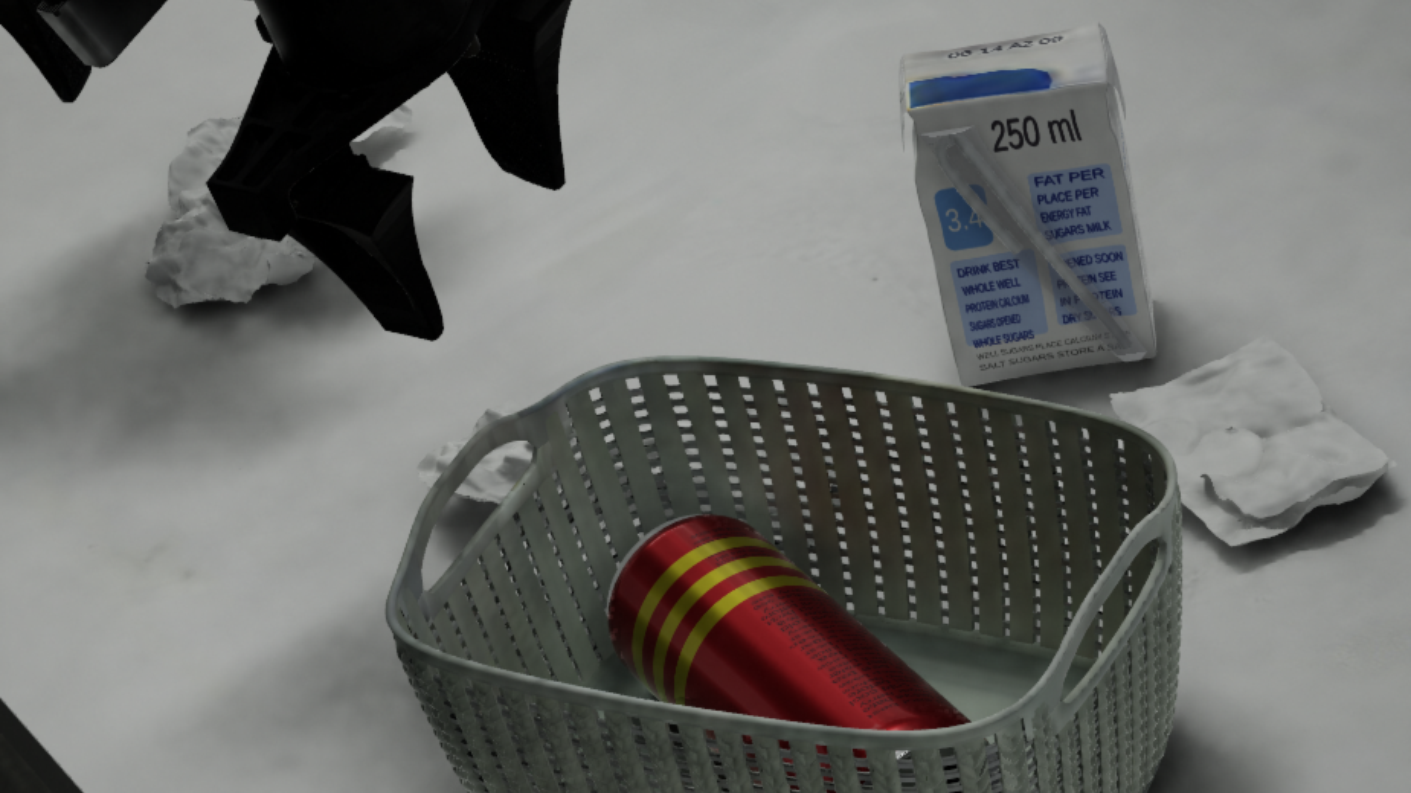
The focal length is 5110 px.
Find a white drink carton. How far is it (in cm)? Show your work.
Position in the image: (1009, 142)
Edge pixels: (1000, 41), (1054, 370)
Size in the image = √((1054 - 1000)² + (370 - 41)²) = 333 px
Real size ≈ 11.1 cm
Depth = focal length × real size / size in the image = 5110 × 11.1 / 333 = 170.3 cm
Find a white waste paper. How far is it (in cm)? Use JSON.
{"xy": [1247, 481], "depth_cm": 155.8}
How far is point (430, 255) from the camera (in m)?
1.770
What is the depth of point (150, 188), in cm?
184.2
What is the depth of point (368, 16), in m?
1.440
